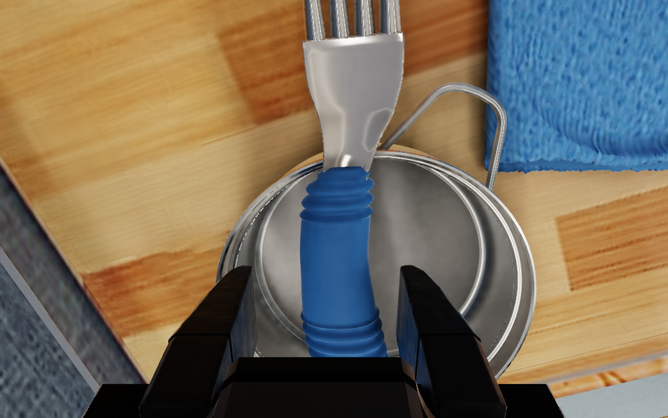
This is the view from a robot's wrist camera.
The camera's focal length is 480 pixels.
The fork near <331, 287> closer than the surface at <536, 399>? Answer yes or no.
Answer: no
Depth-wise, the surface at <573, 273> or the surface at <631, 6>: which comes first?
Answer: the surface at <631, 6>
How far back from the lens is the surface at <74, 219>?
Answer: 17.7 cm
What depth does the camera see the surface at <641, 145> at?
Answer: 15.9 cm
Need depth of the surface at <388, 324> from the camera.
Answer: 18.8 cm
